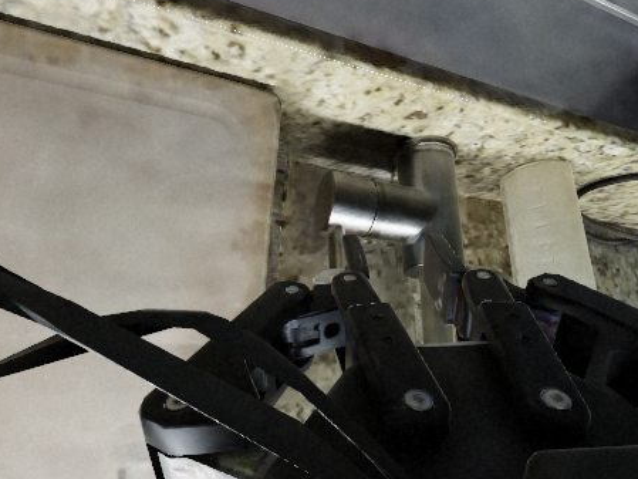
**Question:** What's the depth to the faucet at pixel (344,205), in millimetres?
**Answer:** 282mm

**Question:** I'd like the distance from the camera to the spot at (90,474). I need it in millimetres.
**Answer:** 204mm

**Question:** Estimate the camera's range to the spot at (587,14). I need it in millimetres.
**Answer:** 369mm

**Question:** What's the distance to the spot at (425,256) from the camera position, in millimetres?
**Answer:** 169mm

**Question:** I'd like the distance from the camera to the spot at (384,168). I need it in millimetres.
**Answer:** 374mm

